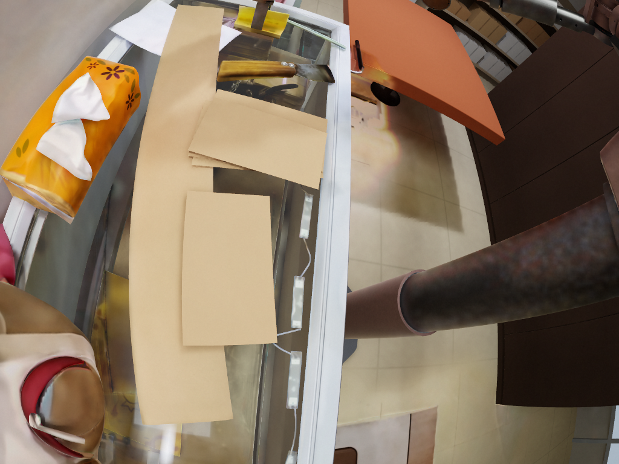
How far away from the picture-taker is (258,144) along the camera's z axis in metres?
0.393

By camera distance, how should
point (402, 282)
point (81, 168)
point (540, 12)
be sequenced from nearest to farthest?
1. point (81, 168)
2. point (540, 12)
3. point (402, 282)

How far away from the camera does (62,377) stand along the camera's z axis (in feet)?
0.479

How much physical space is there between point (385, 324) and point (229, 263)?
0.536m

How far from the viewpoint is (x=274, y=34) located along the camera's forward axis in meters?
0.499

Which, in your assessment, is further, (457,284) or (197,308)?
(457,284)

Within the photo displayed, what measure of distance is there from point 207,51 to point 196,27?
0.299ft

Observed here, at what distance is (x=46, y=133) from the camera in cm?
21.2

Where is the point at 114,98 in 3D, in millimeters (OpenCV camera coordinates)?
(-241, -165, 275)

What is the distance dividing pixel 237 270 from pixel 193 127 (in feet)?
0.713

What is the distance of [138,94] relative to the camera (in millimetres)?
328

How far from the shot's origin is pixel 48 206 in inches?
9.26

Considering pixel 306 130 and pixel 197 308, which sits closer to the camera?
pixel 197 308

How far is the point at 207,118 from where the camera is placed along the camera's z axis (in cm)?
37.6

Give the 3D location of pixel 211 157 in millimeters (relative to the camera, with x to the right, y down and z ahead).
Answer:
(-132, -99, 364)

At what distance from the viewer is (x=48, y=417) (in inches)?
4.59

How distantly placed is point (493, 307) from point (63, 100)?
700 mm
